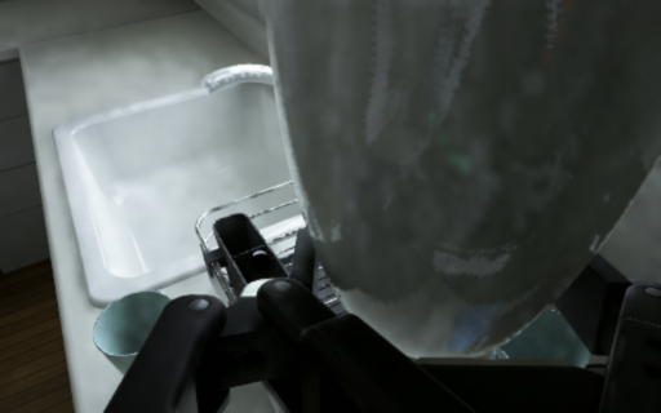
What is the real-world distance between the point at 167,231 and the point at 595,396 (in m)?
1.139

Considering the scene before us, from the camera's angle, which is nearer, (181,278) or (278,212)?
(181,278)

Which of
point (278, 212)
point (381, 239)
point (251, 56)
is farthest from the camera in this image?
point (251, 56)

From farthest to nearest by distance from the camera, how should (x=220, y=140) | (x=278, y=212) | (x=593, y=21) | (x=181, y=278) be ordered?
1. (x=220, y=140)
2. (x=278, y=212)
3. (x=181, y=278)
4. (x=593, y=21)

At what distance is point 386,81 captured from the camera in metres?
0.079

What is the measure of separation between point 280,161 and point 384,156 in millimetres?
1204

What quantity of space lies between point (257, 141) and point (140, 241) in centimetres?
43.3

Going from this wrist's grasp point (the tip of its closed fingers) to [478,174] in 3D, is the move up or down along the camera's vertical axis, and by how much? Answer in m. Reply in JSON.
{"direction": "up", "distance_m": 0.019}

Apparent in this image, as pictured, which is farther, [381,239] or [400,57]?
[381,239]

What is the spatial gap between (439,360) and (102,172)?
4.140ft

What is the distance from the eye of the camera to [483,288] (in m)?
0.104

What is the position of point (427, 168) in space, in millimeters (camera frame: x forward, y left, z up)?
(85, -17, 7)

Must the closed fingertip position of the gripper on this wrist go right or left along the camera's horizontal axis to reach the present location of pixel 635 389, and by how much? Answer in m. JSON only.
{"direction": "right", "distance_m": 0.017}

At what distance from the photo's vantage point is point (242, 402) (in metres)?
0.597

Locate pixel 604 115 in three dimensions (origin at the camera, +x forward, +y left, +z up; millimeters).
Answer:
(77, -44, 14)

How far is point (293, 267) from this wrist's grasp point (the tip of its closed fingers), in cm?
5.8

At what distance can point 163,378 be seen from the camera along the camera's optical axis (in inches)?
3.46

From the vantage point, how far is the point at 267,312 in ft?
0.360

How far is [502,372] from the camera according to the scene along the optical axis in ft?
0.303

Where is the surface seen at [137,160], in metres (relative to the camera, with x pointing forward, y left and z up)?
(1.248, 0.497, 0.118)

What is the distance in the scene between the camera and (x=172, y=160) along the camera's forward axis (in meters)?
1.295

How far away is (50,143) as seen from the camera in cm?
109.4

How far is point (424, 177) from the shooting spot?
87 mm

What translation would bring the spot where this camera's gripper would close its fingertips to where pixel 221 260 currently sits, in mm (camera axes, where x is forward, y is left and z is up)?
(440, 171, -54)

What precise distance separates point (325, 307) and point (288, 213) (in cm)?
106.9

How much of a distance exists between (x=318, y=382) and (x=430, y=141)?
0.051 metres

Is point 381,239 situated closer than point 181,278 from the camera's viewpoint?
Yes
